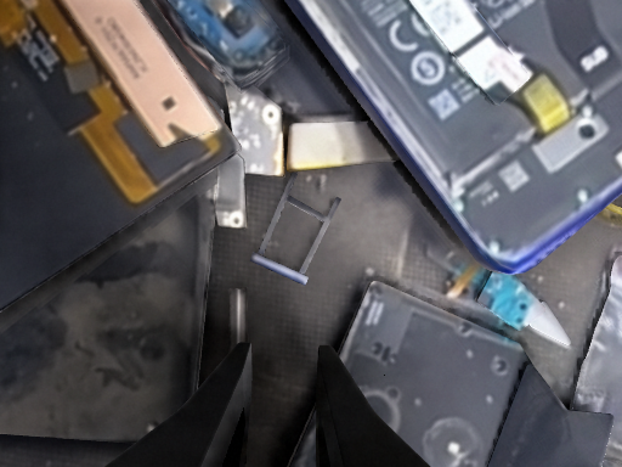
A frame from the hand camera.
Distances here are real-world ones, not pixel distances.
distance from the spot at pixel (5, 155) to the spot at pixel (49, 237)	0.9 inches
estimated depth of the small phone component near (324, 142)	5.1 inches
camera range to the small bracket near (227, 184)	5.0 inches
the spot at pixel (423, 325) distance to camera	5.0 inches
